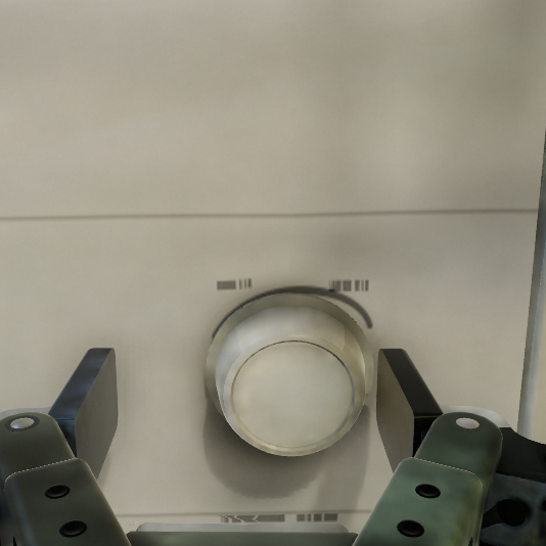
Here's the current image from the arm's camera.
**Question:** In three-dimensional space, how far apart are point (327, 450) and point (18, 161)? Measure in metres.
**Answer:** My estimate is 0.112 m.

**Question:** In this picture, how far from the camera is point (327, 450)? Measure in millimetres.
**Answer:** The camera is 184 mm from point (327, 450).

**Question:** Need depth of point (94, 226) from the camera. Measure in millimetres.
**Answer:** 165 mm from the camera.

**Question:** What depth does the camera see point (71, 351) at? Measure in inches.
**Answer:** I'd say 6.8 in.

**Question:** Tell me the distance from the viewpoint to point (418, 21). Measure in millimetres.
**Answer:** The depth is 155 mm.

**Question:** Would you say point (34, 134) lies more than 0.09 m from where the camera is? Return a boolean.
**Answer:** true

